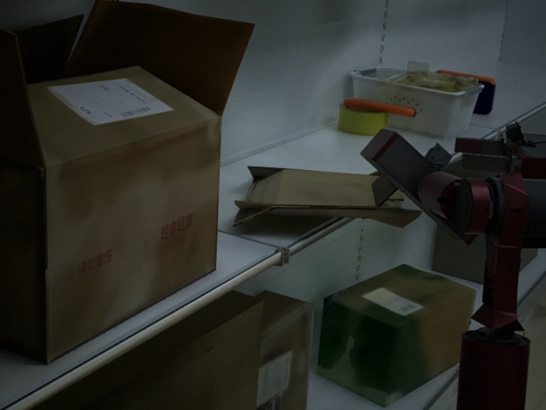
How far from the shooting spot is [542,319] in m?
2.703

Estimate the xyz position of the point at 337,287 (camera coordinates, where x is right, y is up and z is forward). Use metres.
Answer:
(0.149, -0.192, 2.127)

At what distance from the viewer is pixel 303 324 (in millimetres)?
1722

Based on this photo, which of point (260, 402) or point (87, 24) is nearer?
point (87, 24)

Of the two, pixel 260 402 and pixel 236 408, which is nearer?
pixel 236 408

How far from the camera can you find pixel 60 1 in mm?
1158

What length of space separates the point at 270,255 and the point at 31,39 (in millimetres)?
399

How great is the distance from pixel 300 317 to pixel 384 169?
679mm

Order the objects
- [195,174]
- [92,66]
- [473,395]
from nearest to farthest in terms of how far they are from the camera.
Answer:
[473,395]
[195,174]
[92,66]

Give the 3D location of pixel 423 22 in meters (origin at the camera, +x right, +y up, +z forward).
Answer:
(0.363, 0.440, 2.220)

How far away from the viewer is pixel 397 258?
7.991 feet

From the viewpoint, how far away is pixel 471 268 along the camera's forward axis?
2.612 meters

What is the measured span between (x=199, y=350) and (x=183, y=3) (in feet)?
1.686

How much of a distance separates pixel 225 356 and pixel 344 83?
768 mm

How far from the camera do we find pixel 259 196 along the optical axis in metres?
1.313

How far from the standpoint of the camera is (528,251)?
2753 millimetres

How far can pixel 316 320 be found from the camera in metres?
2.068
